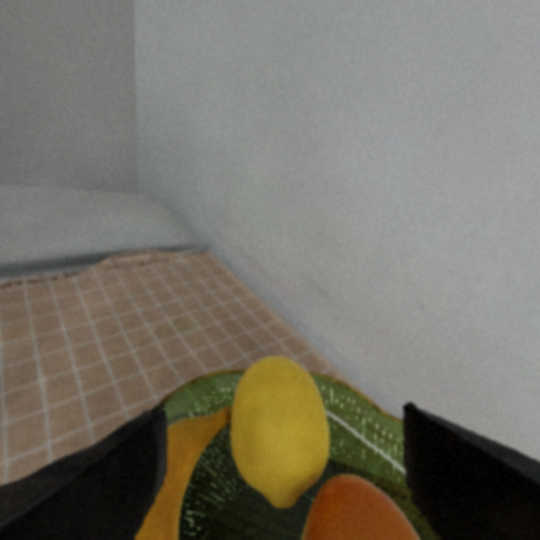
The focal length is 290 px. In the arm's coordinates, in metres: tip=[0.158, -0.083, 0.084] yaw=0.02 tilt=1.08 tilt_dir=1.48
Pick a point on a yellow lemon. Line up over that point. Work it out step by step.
Yellow lemon: pixel (272, 456)
Spot straight below the gripper: below the image
Error right in the image ≈ 0.012 m
Error up in the image ≈ 0.033 m
Image right, in the arm's axes = (cos(yaw), sin(yaw)) = (cos(0.02), sin(0.02)) = (1.000, 0.020)
Image up, in the arm's axes = (-sin(yaw), cos(yaw)) = (-0.020, 1.000)
Move = error right · image right + error up · image up = 0.012 · (1.000, 0.020) + 0.033 · (-0.020, 1.000) = (0.011, 0.033) m
Goal = tip + move = (0.158, -0.083) + (0.011, 0.033) = (0.169, -0.050) m
Length of the move = √(0.011² + 0.033²) = 0.035 m
Lined up before moving (within 0.02 m)? 0.035 ≥ 0.02, so no
